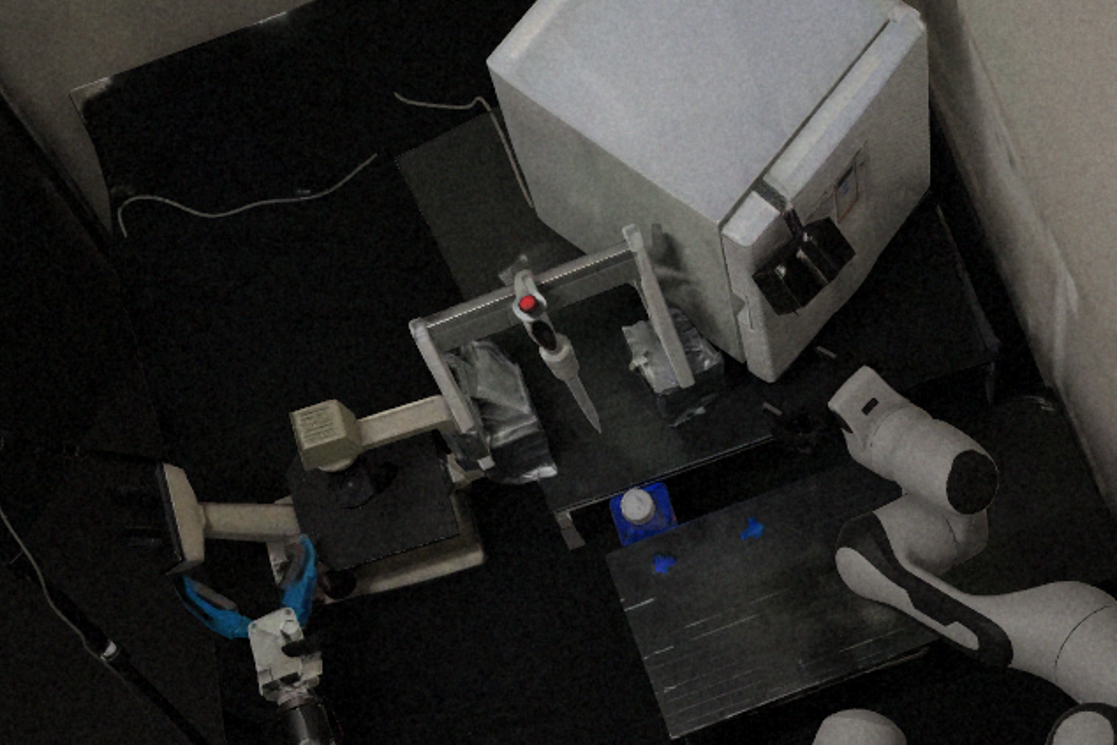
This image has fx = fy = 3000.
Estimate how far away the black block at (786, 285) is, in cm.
345.8
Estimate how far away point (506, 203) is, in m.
3.89
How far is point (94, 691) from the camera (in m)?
4.71
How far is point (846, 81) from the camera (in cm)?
335.7
